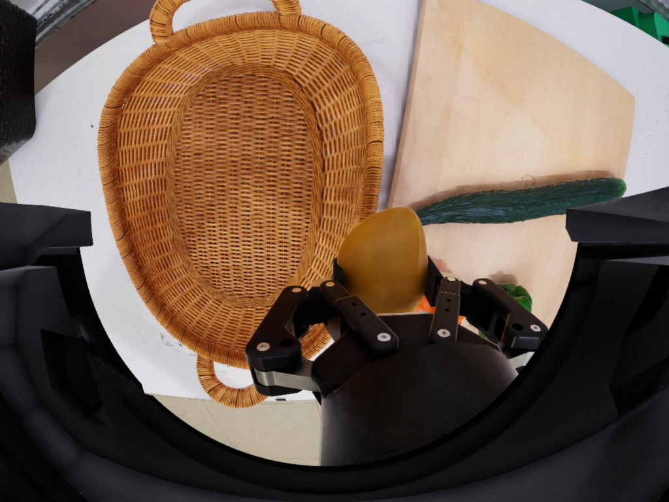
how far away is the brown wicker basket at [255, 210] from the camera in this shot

~317 mm

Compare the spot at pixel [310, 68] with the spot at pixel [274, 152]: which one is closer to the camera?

the spot at pixel [310, 68]

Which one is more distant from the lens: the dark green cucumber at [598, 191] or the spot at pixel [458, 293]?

the dark green cucumber at [598, 191]

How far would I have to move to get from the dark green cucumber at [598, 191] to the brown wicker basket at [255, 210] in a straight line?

~414 mm

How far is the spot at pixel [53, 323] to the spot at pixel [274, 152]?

~304 mm

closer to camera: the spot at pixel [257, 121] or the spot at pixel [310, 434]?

the spot at pixel [257, 121]

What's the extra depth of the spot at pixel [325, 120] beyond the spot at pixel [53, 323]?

~261 mm

